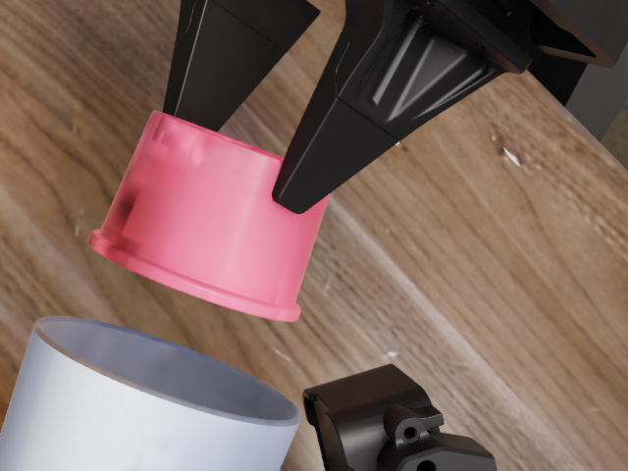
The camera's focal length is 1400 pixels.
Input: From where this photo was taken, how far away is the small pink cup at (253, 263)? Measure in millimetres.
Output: 401 millimeters.
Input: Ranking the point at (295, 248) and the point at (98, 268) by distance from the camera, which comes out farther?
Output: The point at (98, 268).
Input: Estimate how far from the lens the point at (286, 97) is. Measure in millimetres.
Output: 632 millimeters.
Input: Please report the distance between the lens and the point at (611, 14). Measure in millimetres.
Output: 367 millimeters.
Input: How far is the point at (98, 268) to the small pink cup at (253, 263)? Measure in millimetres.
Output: 219 millimeters.
